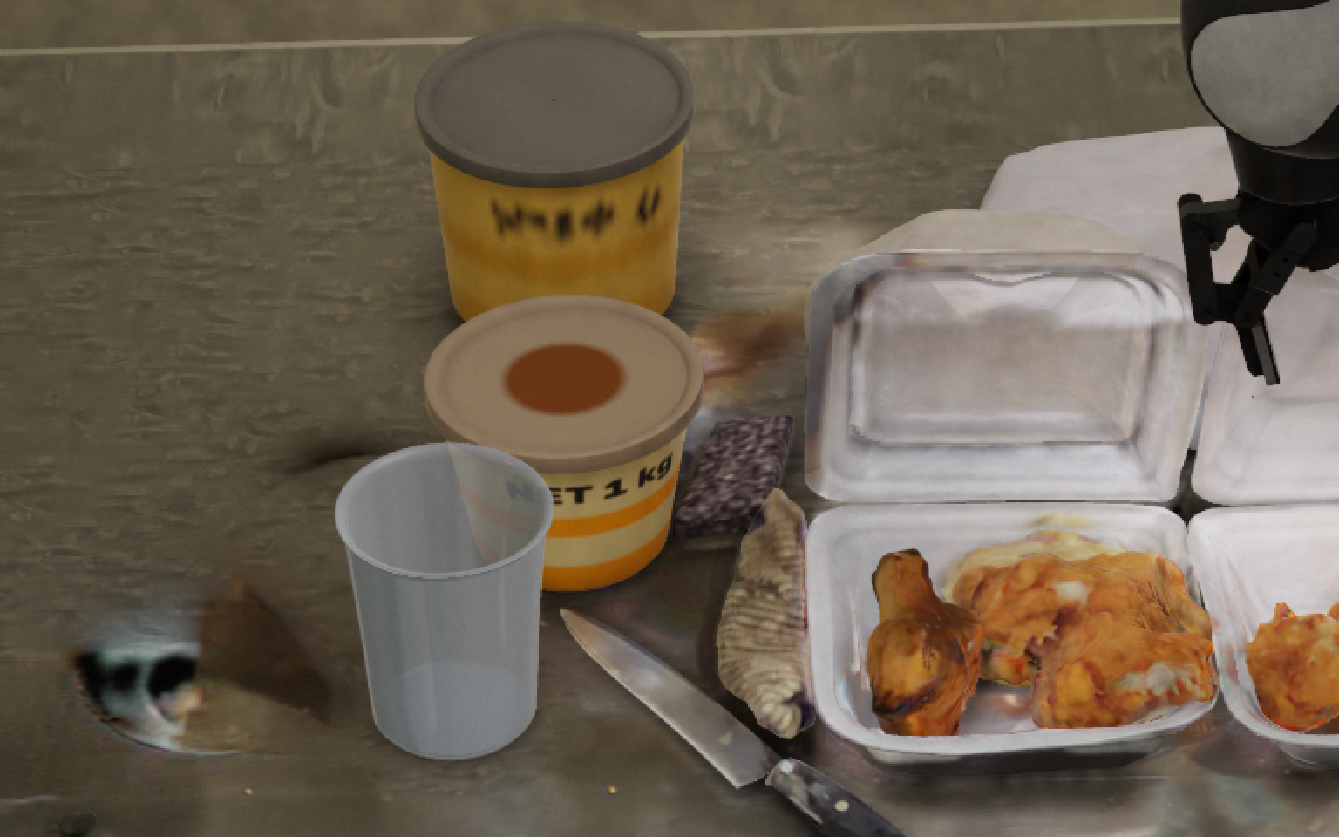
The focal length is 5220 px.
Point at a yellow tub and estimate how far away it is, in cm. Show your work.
Position in the image: (513, 173)
Edge pixels: (432, 172), (681, 166)
Span in the image = √((681 - 432)² + (172 - 166)²) = 249 px
Physical span ≈ 13.4 cm
Depth = focal length × physical span / span in the image = 5220 × 13.4 / 249 = 280.9 cm
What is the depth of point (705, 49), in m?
3.098
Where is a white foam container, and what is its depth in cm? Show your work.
Position in the image: (1074, 340)
Edge pixels: (807, 375), (1204, 375)
Span in the image = 1204 - 807 = 397 px
Physical span ≈ 19.6 cm
Depth = focal length × physical span / span in the image = 5220 × 19.6 / 397 = 257.7 cm
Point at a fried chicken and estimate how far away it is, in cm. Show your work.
Position in the image: (1085, 687)
Edge pixels: (1035, 674), (1211, 661)
Span in the image = √((1211 - 1035)² + (674 - 661)²) = 176 px
Physical span ≈ 8.6 cm
Depth = focal length × physical span / span in the image = 5220 × 8.6 / 176 = 255.1 cm
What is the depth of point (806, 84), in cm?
306.5
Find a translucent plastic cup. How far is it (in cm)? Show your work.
Position in the image: (443, 539)
Edge pixels: (444, 442), (444, 759)
Span in the image = 759 - 442 = 317 px
Physical span ≈ 15.6 cm
Depth = focal length × physical span / span in the image = 5220 × 15.6 / 317 = 256.9 cm
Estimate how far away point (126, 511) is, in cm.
274.6
